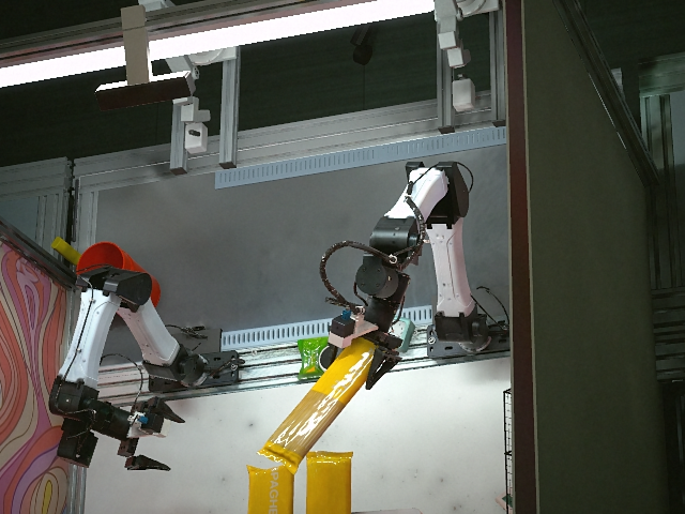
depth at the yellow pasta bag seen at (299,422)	10 ft
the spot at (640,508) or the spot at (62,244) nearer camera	the spot at (640,508)
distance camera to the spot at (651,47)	15 ft
